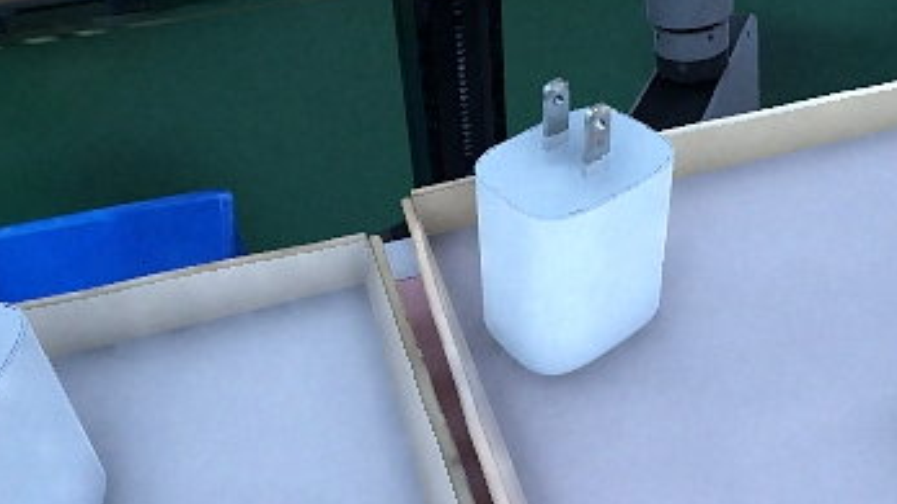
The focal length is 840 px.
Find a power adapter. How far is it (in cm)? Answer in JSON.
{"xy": [572, 228], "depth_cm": 16.5}
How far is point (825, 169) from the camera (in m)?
0.250
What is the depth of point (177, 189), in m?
2.285
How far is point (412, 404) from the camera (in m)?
0.175
